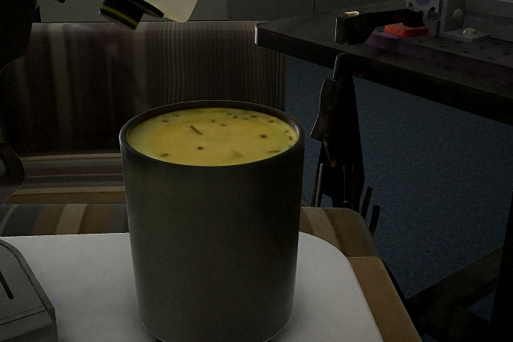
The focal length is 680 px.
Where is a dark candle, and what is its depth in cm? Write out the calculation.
Location: (233, 280)
Edges: (128, 221), (299, 221)
Size in the image = 299 - 128 = 171 px
Physical size ≈ 8.1 cm
Depth = focal length * physical size / size in the image = 680 * 8.1 / 171 = 32.2 cm
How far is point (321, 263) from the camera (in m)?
0.402
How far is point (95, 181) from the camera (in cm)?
105.2
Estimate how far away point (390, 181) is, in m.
2.053
